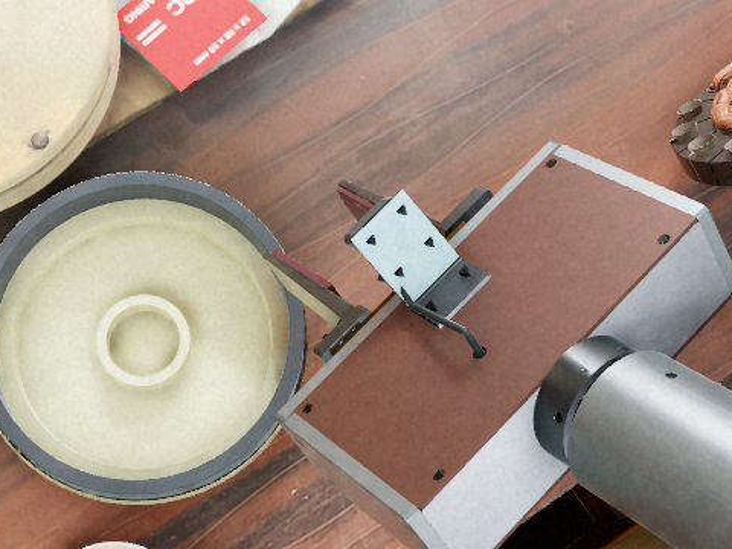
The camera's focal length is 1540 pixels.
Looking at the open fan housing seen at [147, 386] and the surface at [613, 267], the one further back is the open fan housing seen at [147, 386].
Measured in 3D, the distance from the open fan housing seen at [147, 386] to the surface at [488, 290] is 0.230 meters.
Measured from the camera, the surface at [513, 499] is 0.530 meters away.
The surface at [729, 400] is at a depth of 0.479 meters.
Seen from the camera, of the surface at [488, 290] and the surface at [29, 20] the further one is the surface at [29, 20].
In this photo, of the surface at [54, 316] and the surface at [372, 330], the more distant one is the surface at [54, 316].
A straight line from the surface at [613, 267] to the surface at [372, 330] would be 0.093 meters long.
